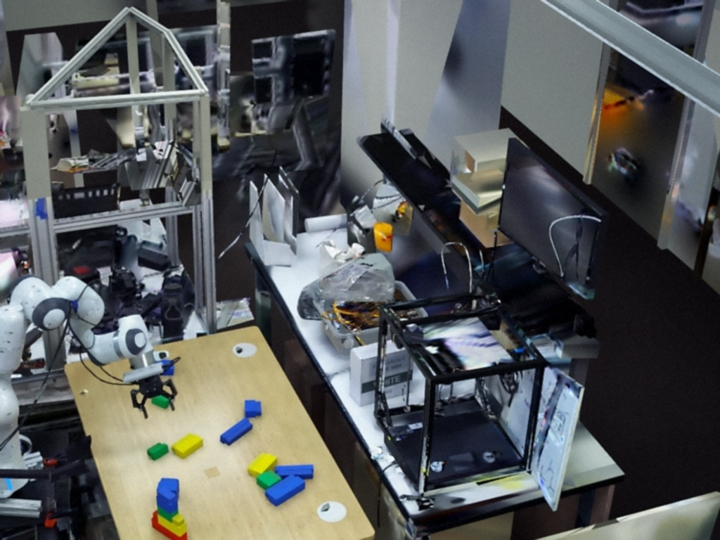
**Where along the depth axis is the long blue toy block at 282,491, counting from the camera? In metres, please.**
3.89

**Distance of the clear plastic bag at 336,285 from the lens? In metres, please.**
4.35

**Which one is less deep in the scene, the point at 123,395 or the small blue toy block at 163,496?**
small blue toy block at 163,496

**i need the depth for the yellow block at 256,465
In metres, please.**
4.00

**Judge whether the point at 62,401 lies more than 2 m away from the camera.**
yep

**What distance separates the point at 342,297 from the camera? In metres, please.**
4.38

